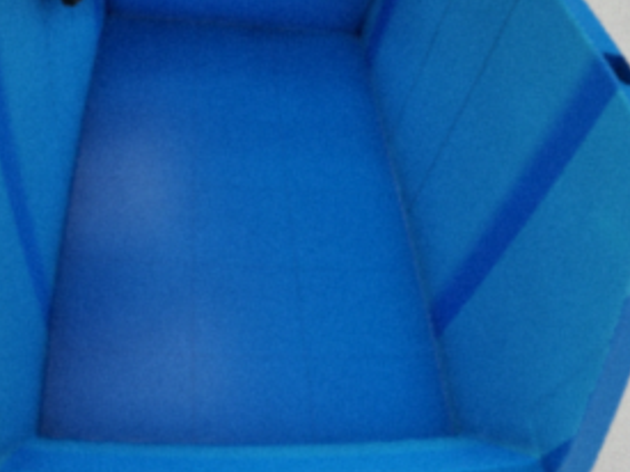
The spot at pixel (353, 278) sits 22.3 cm from the camera.
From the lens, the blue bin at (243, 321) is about 20.4 cm away.
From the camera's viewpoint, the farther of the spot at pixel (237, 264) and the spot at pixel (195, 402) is the spot at pixel (237, 264).
